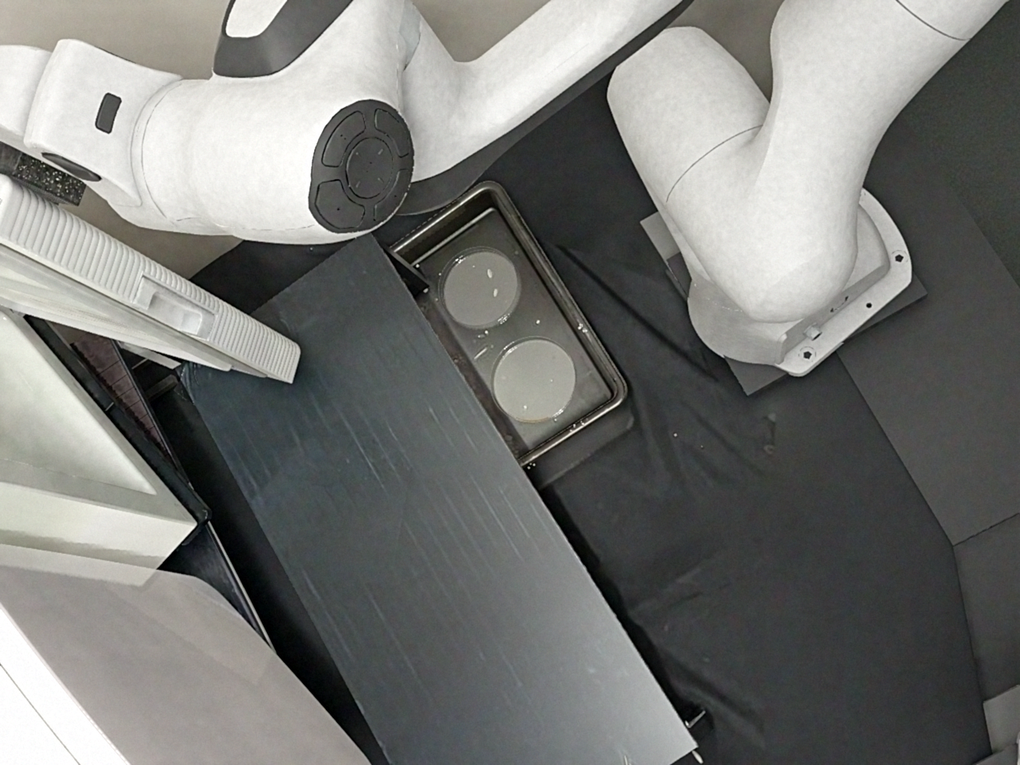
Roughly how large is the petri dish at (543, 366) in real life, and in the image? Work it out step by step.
True size ≈ 9.6 cm
Edge pixels: (533, 336), (533, 423)
Size in the image = 423 - 336 = 87 px
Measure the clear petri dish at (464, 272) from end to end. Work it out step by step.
True size ≈ 9.1 cm
Edge pixels: (451, 317), (509, 259)
Size in the image = √((509 - 451)² + (317 - 259)²) = 82 px
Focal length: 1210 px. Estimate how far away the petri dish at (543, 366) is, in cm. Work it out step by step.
Distance from the camera = focal length × true size / size in the image = 1210 × 9.6 / 87 = 133.5 cm
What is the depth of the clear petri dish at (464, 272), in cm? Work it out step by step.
Distance from the camera = focal length × true size / size in the image = 1210 × 9.1 / 82 = 134.3 cm
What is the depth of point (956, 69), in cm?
200.5
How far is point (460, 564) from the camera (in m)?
1.129
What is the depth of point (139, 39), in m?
1.082
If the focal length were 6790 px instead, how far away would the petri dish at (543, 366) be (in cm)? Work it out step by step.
Distance from the camera = focal length × true size / size in the image = 6790 × 9.6 / 87 = 749.2 cm
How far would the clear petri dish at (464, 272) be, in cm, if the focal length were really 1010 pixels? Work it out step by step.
Distance from the camera = focal length × true size / size in the image = 1010 × 9.1 / 82 = 112.1 cm
